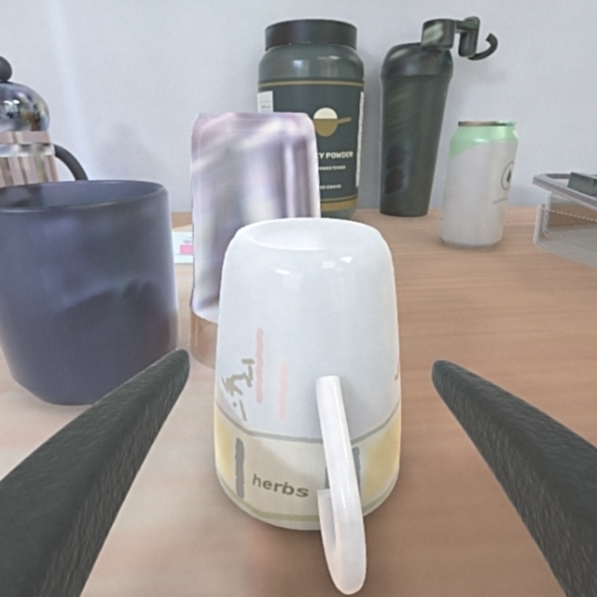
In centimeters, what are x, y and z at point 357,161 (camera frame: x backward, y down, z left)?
(-53.9, -17.6, -7.6)

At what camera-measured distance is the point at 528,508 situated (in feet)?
0.287

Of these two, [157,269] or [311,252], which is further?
[157,269]

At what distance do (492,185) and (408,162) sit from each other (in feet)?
0.555

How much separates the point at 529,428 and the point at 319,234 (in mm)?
81

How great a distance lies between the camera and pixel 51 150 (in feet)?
1.484

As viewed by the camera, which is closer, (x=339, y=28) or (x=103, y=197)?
(x=103, y=197)

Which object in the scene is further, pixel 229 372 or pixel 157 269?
pixel 157 269

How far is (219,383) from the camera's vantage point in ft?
0.450

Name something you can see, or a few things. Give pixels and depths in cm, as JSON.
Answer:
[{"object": "drink can", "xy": [476, 215], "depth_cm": 41.5}, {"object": "black shaker bottle", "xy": [413, 109], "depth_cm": 52.3}]

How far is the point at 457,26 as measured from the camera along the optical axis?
48.3 centimetres

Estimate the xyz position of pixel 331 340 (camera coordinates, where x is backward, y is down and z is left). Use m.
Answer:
(-0.115, 0.011, -0.009)

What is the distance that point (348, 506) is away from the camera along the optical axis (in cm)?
9.9

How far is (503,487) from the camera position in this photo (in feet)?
0.323

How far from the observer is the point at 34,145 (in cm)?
43.0

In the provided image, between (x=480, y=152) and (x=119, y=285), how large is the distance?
355 millimetres

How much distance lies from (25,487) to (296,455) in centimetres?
7.0

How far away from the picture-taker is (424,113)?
0.525 meters
